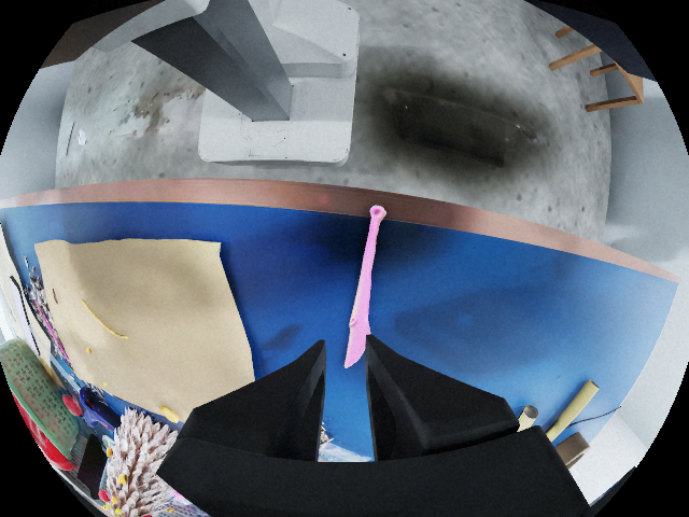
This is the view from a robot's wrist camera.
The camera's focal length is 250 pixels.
**Question:** Report the blue glue gun at x=114, y=416's offset above or below the gripper's aim line in the gripper's frame.
(A) down: 19.8 centimetres
(B) up: 19.8 centimetres
**Answer:** (A) down: 19.8 centimetres

**Question:** Relative to the gripper, where exactly is the pink plastic knife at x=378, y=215: left/right, above/below, ahead/behind?
(A) right: 1.7 centimetres / up: 5.6 centimetres / forward: 3.7 centimetres
(B) right: 1.7 centimetres / down: 5.6 centimetres / forward: 3.7 centimetres
**Answer:** (A) right: 1.7 centimetres / up: 5.6 centimetres / forward: 3.7 centimetres

**Question:** Give the fingertip-relative position of the pale yellow tube at x=587, y=391, gripper frame.
(A) right: 32.2 centimetres / up: 14.9 centimetres / forward: 3.0 centimetres
(B) left: 32.2 centimetres / up: 14.9 centimetres / forward: 3.0 centimetres
(C) left: 32.2 centimetres / down: 14.9 centimetres / forward: 3.0 centimetres
(D) right: 32.2 centimetres / down: 14.9 centimetres / forward: 3.0 centimetres
**Answer:** (D) right: 32.2 centimetres / down: 14.9 centimetres / forward: 3.0 centimetres

**Question:** How far left or right of the fingertips is the tan paper sheet at x=163, y=299?
(A) left: 13.1 centimetres
(B) right: 13.1 centimetres
**Answer:** (A) left: 13.1 centimetres

